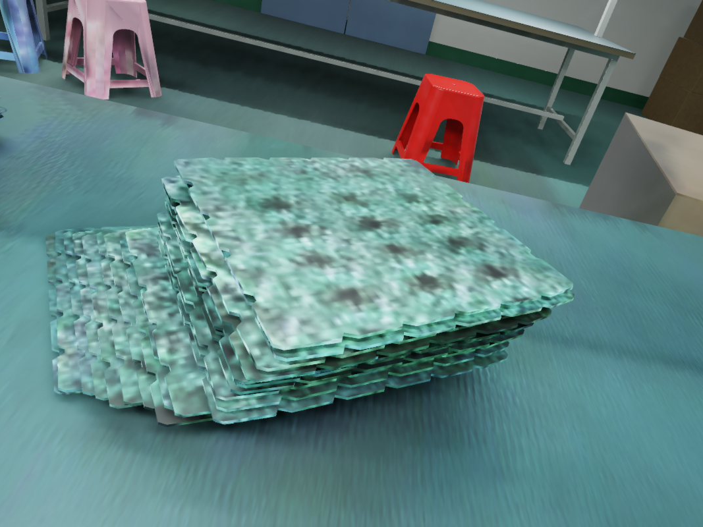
The distance from the camera to the stacked board panels at x=399, y=223 is 27.7 centimetres.
Point x=435, y=499 appears at a camera distance of 26.0 centimetres.
Point x=311, y=318 has a depth from the camera of 19.7 centimetres.
